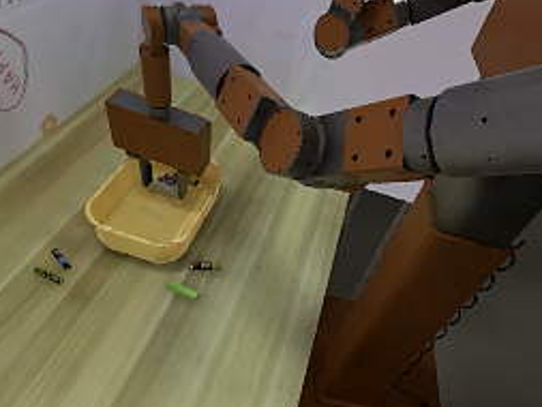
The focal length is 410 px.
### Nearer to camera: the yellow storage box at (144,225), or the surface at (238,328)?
The surface at (238,328).

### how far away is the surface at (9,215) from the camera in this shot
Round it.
71 cm.

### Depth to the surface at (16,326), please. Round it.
57 cm.

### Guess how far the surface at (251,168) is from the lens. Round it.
92 cm.

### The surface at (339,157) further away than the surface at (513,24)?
No.

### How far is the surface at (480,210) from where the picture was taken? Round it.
57 cm.

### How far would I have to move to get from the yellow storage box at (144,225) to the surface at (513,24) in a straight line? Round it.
62 cm.

